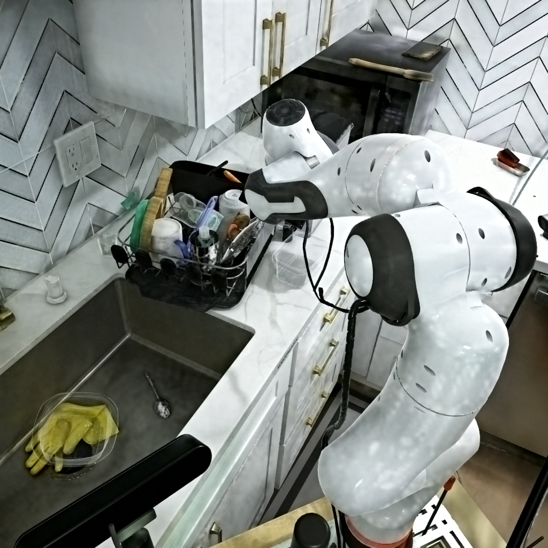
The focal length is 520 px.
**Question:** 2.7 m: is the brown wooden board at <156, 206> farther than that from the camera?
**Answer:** No

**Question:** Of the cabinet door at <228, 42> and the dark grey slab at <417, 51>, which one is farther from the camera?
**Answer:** Probably the dark grey slab.

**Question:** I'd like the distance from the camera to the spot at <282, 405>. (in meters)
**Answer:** Maybe 1.40 m.

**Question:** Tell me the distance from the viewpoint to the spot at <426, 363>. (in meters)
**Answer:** It's 0.56 m away.

